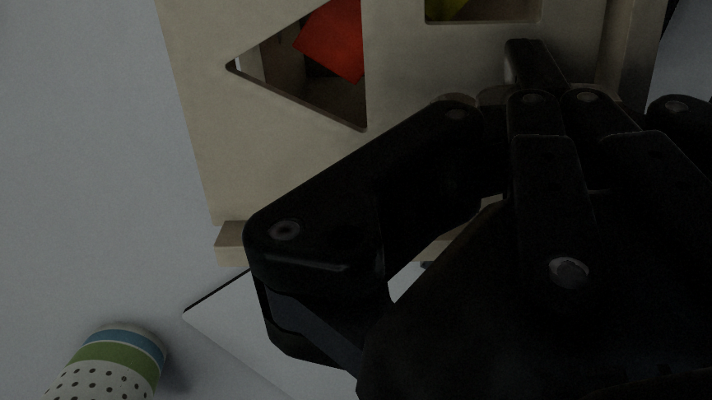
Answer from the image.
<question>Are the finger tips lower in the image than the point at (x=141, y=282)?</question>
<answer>No.</answer>
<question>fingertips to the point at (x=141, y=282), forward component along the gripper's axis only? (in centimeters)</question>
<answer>12.4 centimeters more.</answer>
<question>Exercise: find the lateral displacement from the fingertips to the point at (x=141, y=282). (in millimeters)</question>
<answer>232 millimeters to the left, roughly.</answer>
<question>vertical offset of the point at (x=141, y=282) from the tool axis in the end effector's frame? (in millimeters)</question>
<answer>Move the gripper 227 millimeters down.</answer>
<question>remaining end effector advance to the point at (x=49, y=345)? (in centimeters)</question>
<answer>12.2 centimeters in the pointing direction.</answer>
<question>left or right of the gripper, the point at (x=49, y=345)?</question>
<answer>Confirmed: left.</answer>
